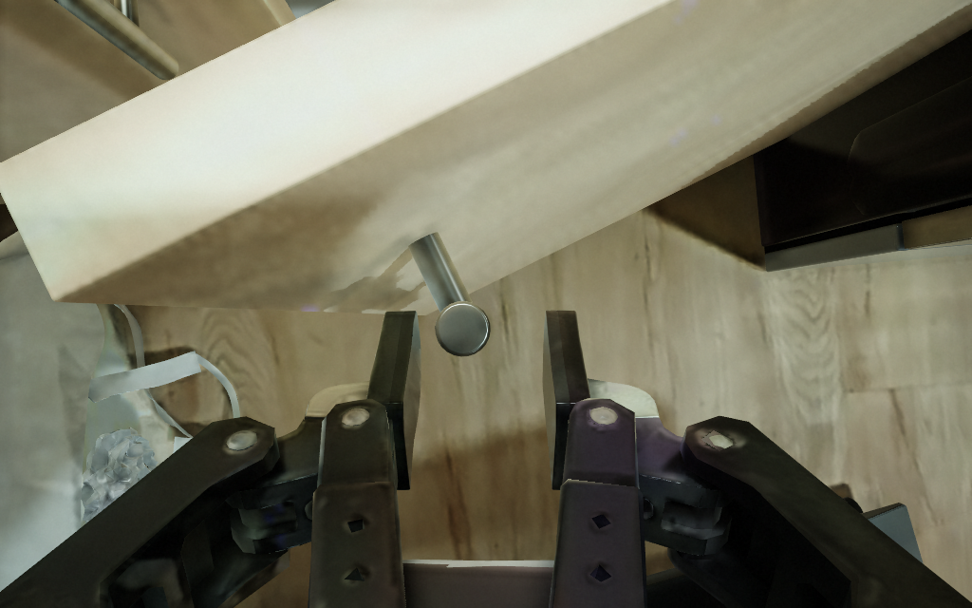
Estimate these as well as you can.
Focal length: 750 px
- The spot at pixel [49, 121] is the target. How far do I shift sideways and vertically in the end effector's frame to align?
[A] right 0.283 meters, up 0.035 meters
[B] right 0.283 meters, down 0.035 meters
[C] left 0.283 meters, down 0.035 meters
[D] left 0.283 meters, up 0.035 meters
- [C] left 0.283 meters, down 0.035 meters
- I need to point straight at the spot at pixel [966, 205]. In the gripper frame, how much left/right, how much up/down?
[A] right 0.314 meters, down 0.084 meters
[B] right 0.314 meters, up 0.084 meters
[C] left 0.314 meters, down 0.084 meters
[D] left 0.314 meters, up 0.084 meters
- [A] right 0.314 meters, down 0.084 meters
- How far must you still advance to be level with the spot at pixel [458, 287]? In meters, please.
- 0.023 meters
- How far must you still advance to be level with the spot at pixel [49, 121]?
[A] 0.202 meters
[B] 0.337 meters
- [B] 0.337 meters
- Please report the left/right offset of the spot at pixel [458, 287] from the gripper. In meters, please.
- left 0.006 meters
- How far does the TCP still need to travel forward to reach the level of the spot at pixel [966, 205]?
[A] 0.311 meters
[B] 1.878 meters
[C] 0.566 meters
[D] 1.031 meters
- [A] 0.311 meters
